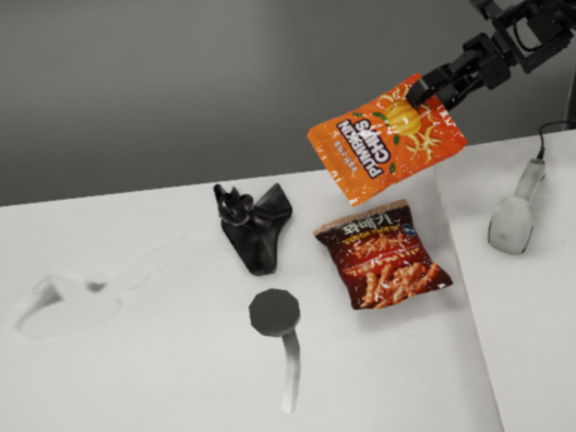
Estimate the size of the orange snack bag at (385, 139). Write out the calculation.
True size ≈ 21.3 cm
Opposite edges: (328, 170), (444, 109)
Apparent size = sqrt((444 - 328)^2 + (170 - 109)^2) = 131 px
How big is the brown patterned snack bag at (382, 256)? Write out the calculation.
True size ≈ 14.4 cm
Opposite edges: (341, 279), (418, 237)
Apparent size = sqrt((418 - 341)^2 + (279 - 237)^2) = 88 px
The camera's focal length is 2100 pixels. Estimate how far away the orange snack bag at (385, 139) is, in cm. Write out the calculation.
Distance = focal length * true size / apparent size = 2100 * 21.3 / 131 = 341.5 cm
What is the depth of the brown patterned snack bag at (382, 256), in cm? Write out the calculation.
Distance = focal length * true size / apparent size = 2100 * 14.4 / 88 = 343.6 cm
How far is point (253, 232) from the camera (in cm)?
342.6
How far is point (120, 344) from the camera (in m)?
3.328
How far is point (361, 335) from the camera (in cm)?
334.3
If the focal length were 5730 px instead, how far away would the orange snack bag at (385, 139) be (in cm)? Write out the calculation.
Distance = focal length * true size / apparent size = 5730 * 21.3 / 131 = 931.7 cm
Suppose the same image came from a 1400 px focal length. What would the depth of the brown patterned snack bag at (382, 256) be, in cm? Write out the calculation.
Distance = focal length * true size / apparent size = 1400 * 14.4 / 88 = 229.1 cm
